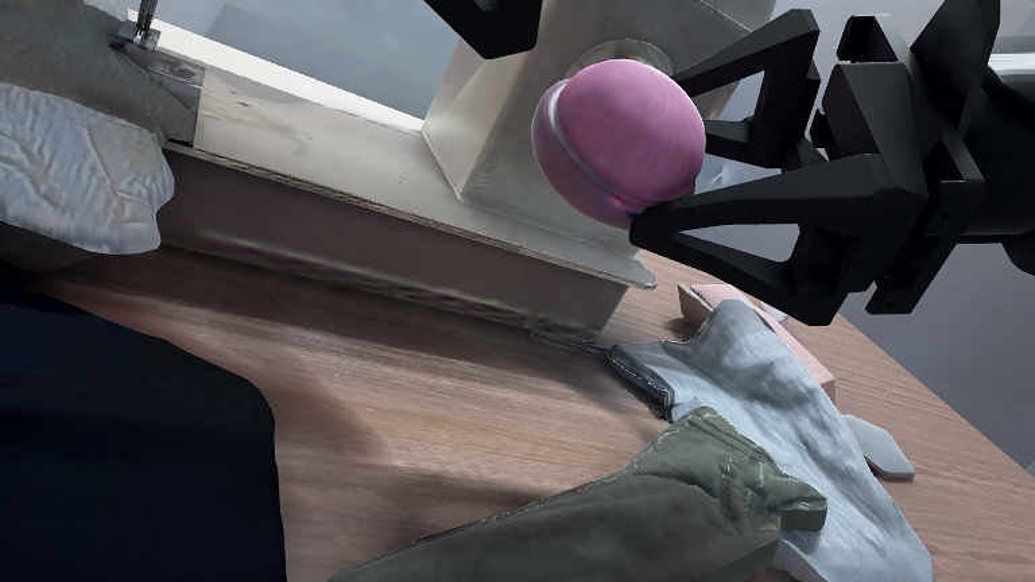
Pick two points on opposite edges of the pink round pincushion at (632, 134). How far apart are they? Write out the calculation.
True span ≈ 5.8 cm
Opposite edges: (548, 181), (692, 101)
Span in pixels = √((692 − 548)² + (181 − 101)²) = 165 px
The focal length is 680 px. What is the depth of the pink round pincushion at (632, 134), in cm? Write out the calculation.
Distance = focal length × true span ÷ span in pixels = 680 × 5.8 ÷ 165 = 23.9 cm
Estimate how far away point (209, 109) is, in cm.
32.8
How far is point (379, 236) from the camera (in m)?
0.351
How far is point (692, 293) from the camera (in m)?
0.529
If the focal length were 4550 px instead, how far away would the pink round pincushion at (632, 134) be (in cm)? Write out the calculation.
Distance = focal length × true span ÷ span in pixels = 4550 × 5.8 ÷ 165 = 159.9 cm
